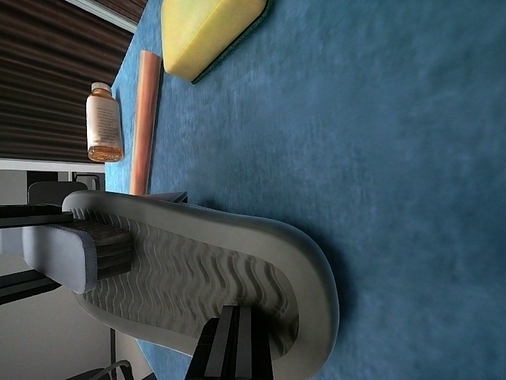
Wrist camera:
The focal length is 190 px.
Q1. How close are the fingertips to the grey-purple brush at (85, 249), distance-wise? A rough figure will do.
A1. approx 10 cm

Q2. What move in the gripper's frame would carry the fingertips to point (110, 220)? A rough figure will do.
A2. You'd move 10 cm left, 4 cm up and 6 cm forward.

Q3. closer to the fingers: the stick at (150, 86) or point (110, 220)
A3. It would be point (110, 220).

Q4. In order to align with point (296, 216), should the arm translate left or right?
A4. Pretty sure it's right.

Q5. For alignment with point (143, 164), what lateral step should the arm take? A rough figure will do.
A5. 16 cm left.

